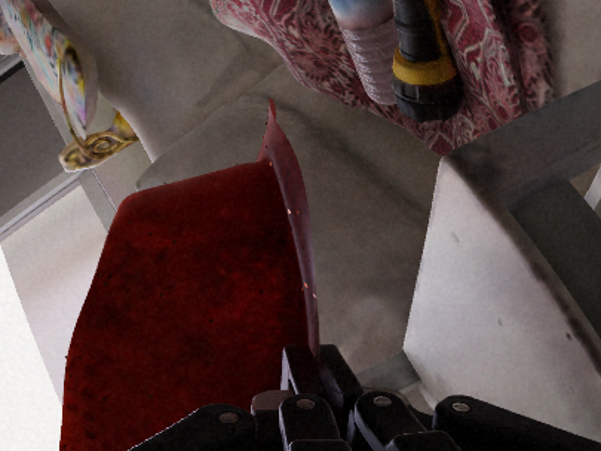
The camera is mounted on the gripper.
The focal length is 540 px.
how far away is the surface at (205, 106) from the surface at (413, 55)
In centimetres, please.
51.0 cm.
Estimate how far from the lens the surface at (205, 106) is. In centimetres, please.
87.6 cm.
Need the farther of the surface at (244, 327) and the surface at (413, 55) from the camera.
The surface at (413, 55).
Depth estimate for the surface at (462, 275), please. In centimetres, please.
27.3 cm.
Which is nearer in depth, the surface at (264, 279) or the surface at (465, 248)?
The surface at (264, 279).
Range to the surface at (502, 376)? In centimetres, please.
27.0 cm.
